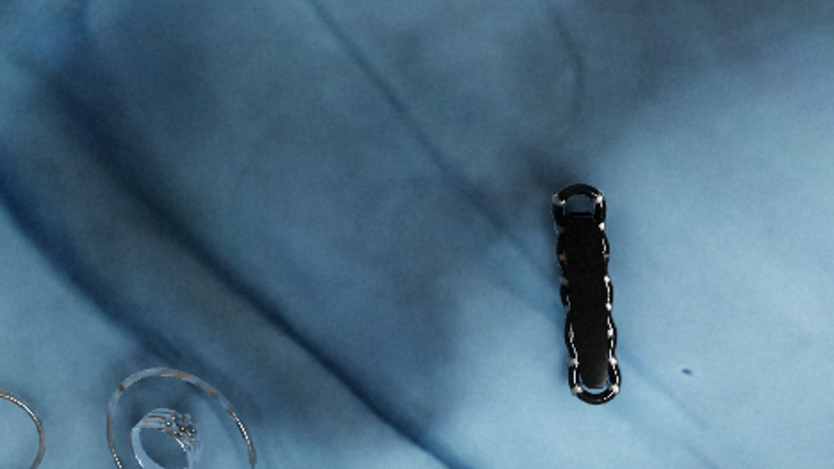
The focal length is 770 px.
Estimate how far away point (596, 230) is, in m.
0.184
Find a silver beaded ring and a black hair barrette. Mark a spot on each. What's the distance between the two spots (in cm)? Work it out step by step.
Silver beaded ring: pixel (189, 455), depth ≈ 20.2 cm
Black hair barrette: pixel (590, 314), depth ≈ 19.1 cm
Offset in the image plane ≈ 10.9 cm
Depth offset = 20.2 - 19.1 = 1.1 cm
Distance = √(offset in the image plane² + depth offset²) = √(10.9² + 1.1²) = 11.0 cm
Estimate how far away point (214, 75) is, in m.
0.192
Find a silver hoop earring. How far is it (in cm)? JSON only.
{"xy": [246, 439], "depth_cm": 19.5}
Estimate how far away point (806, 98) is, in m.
0.179
